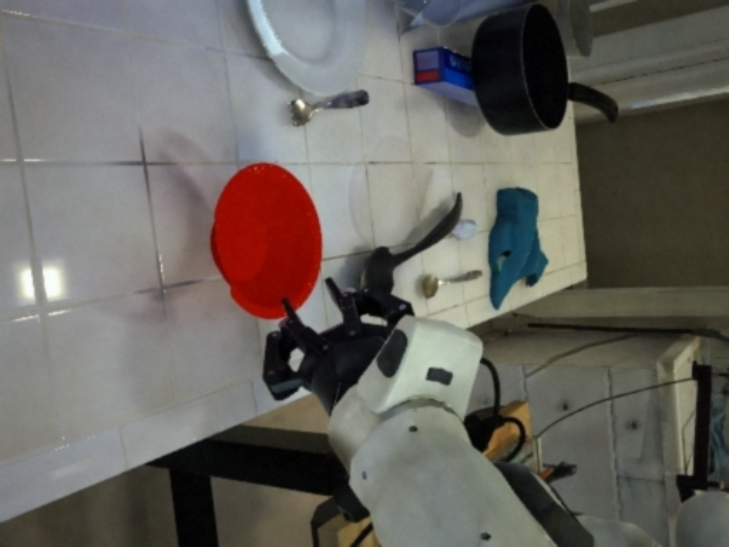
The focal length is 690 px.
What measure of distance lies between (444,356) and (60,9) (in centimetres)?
40.7

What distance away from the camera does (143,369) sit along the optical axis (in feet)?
1.966

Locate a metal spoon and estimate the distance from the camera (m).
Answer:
[430, 288], 0.991 m

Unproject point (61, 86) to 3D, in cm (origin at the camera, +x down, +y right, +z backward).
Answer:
(-14.8, -24.0, -54.9)

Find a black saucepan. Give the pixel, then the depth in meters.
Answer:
(504,91), 0.978 meters

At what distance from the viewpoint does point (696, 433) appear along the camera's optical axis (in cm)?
129.8

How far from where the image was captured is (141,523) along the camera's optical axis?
1650 millimetres

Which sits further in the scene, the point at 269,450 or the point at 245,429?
the point at 245,429

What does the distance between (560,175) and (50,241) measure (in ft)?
3.676

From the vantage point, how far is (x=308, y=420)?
2147 millimetres

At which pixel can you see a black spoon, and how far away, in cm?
(378,269), 87.9 cm

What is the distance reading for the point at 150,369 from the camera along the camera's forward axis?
1.985ft

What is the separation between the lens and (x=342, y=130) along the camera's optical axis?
84.2 cm

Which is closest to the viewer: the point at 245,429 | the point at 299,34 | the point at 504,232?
the point at 299,34

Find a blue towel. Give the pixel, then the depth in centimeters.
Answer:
(514, 230), 115.3 centimeters

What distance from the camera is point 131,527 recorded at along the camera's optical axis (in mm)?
1628

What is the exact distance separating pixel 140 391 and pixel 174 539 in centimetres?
129.0

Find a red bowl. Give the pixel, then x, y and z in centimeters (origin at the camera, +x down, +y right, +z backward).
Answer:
(262,255), at (-1.8, -10.6, -72.0)

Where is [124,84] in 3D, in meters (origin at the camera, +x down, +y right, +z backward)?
(-0.162, -0.206, -0.596)

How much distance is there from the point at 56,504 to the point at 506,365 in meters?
1.585

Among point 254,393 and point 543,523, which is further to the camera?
point 254,393

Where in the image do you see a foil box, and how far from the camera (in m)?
[446,61], 0.957 m

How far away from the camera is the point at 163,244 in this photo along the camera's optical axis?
62.2cm
